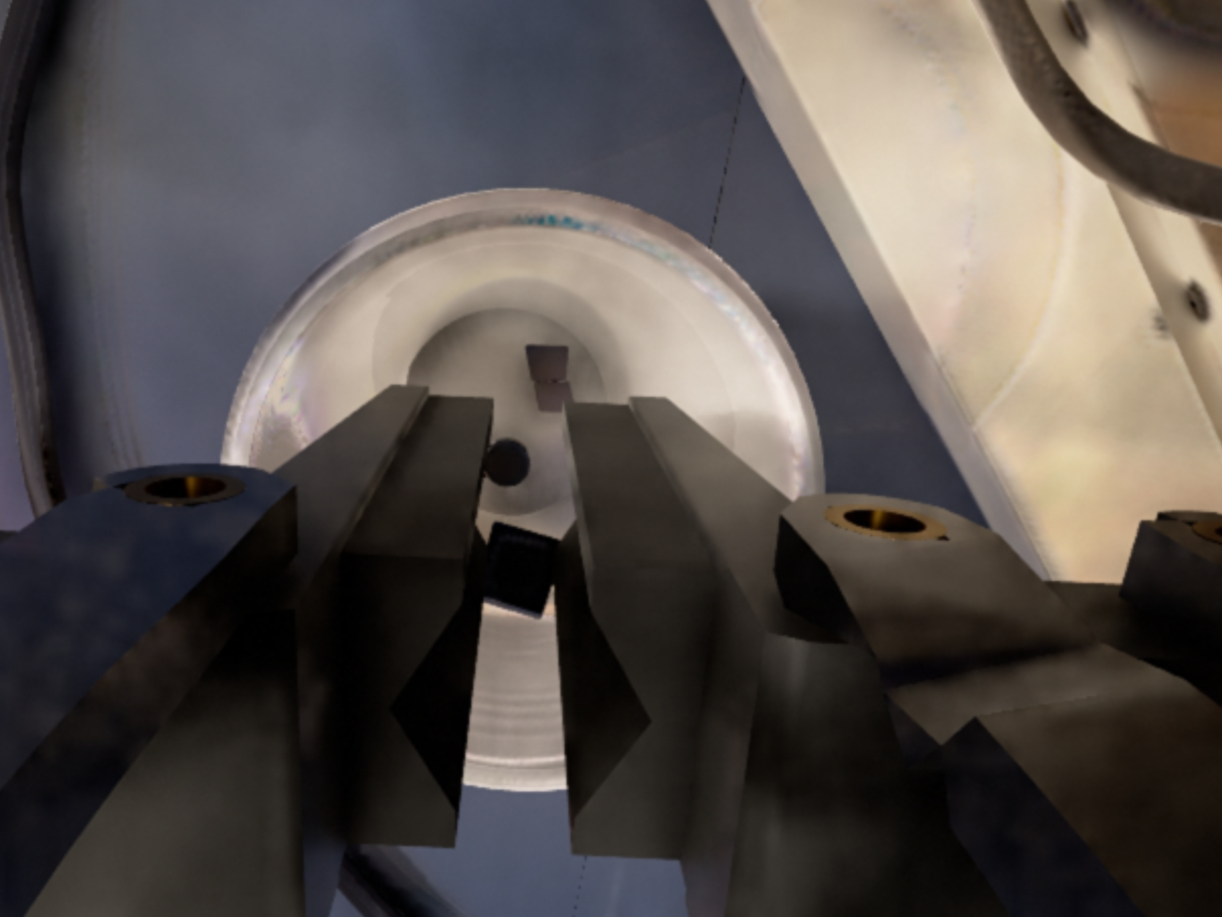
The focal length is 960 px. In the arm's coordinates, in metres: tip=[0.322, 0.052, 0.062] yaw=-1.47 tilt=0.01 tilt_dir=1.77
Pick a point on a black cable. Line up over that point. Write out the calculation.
Black cable: pixel (27, 11)
Spot straight below the gripper: (528, 374)
Gap right in the image: about -0.092 m
Gap up in the image: about 0.062 m
Image right, in the arm's axes = (cos(yaw), sin(yaw)) = (cos(-1.47), sin(-1.47)) = (0.101, -0.995)
Image up, in the arm's axes = (-sin(yaw), cos(yaw)) = (0.995, 0.101)
Move = gap right * image right + gap up * image up = -0.092 * (0.101, -0.995) + 0.062 * (0.995, 0.101) = (0.052, 0.098) m
Target = tip + move = (0.322, 0.052) + (0.052, 0.098) = (0.374, 0.150) m
Length of the move = sqrt(0.052^2 + 0.098^2) = 0.111 m
Lined up to begin with (within 0.02 m)? 0.111 >= 0.02, so no
